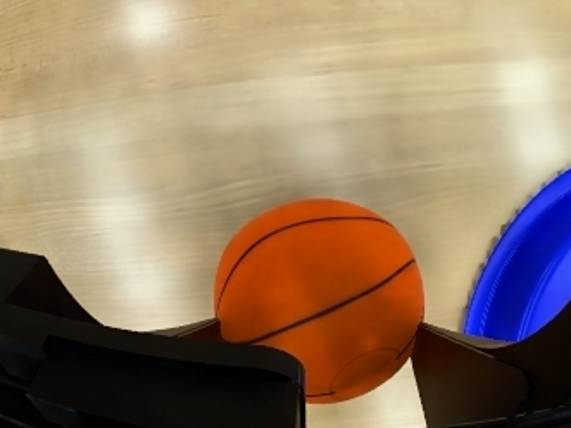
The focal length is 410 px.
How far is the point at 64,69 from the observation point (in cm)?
22.5

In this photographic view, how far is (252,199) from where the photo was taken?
0.737 feet

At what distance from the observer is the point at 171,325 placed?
24.0 cm

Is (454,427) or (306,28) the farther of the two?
(306,28)

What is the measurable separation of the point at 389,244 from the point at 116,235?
0.17m

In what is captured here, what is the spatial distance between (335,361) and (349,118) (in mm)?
132

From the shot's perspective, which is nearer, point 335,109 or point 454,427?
point 454,427

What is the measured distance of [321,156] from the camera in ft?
0.71

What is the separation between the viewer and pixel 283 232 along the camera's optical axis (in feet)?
0.47

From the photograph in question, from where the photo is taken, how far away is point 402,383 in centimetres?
23.2

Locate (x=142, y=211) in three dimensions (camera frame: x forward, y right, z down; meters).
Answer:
(0.232, -0.084, 0.000)

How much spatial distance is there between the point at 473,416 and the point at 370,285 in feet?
0.18

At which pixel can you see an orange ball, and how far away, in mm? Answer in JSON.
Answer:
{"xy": [364, 313], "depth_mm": 129}

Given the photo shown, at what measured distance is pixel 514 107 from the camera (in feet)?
0.67

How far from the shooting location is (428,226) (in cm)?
21.8

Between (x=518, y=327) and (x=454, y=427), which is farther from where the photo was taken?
(x=518, y=327)

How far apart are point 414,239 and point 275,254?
0.11 meters

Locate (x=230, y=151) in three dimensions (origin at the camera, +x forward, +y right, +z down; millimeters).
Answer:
(222, -31, -34)
